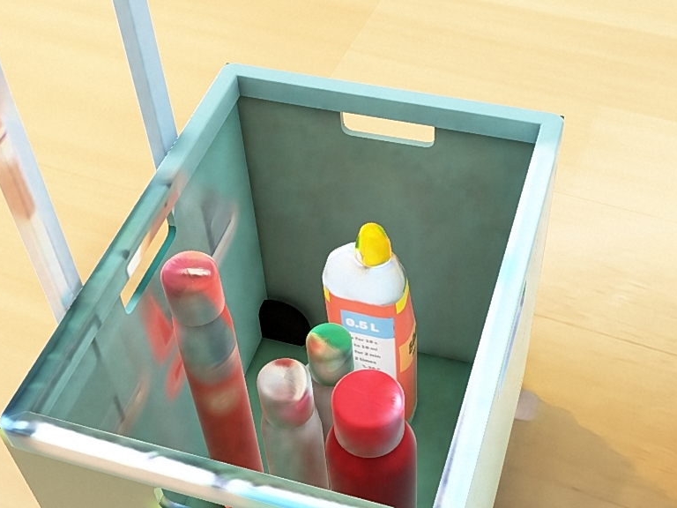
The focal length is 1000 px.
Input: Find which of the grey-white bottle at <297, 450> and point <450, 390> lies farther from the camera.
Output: Point <450, 390>
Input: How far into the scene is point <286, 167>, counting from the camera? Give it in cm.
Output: Roughly 93 centimeters
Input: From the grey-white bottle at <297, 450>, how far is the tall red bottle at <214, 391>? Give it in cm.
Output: Roughly 9 centimeters
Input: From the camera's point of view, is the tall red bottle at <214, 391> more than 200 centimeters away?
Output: No
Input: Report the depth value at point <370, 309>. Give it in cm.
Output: Roughly 87 centimeters
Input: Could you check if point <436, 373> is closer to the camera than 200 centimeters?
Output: Yes
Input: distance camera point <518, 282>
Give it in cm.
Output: Roughly 68 centimeters
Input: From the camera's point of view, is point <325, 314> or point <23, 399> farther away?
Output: Point <325, 314>
